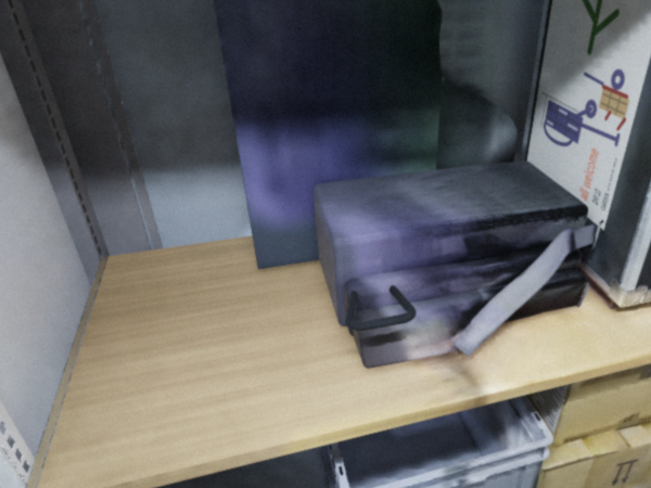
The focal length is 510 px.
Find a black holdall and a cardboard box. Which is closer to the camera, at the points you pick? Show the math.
Black holdall: pixel (458, 266), depth ≈ 90.2 cm
Cardboard box: pixel (584, 474), depth ≈ 107.3 cm
Compare the depths: 90.2 < 107.3
Answer: black holdall
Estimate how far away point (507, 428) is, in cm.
108.9
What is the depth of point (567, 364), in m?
0.85
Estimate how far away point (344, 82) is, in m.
0.92
